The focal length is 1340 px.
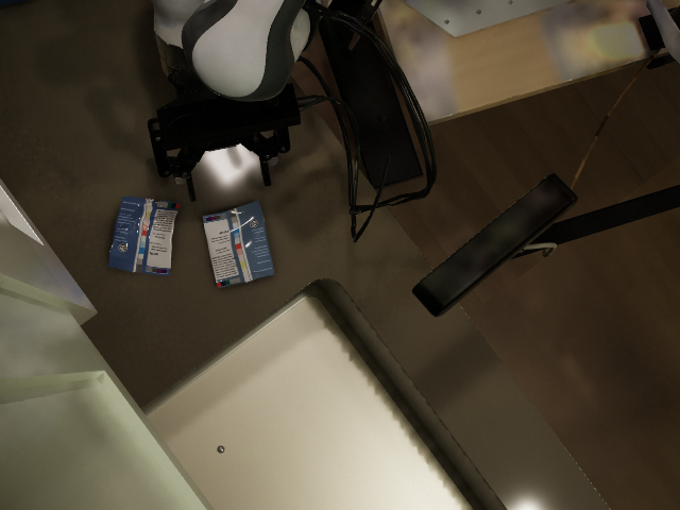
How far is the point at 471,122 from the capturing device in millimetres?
2476

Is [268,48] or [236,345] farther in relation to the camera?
[236,345]

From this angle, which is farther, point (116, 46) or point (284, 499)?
point (284, 499)

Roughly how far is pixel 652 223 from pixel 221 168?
3.993 ft

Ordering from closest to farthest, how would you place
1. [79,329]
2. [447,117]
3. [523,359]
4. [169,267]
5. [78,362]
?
1. [78,362]
2. [79,329]
3. [169,267]
4. [447,117]
5. [523,359]

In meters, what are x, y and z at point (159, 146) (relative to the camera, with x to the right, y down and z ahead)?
(-0.184, -0.111, 1.366)

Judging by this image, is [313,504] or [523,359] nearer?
[313,504]

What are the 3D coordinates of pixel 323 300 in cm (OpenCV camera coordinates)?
(-2.1, 5.8, 172.8)

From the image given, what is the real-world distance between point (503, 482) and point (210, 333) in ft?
1.21

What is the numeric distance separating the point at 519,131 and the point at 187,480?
5.682 feet

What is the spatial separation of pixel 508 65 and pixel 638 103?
3.019 ft

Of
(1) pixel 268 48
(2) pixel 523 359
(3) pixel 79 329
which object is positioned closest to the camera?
(3) pixel 79 329

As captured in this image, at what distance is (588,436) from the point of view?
8.036ft

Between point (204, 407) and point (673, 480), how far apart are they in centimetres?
110.9

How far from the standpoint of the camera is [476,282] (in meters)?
1.23

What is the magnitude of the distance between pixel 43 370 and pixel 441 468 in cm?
122.1

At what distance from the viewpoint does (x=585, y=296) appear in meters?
2.47

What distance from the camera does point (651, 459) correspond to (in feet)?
8.06

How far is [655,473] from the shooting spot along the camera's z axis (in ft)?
8.05

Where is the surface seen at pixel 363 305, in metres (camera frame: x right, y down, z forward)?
(0.027, 0.057, 1.512)

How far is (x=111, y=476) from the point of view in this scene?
58.5cm

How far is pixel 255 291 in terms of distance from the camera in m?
1.50

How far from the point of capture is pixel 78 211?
4.892ft
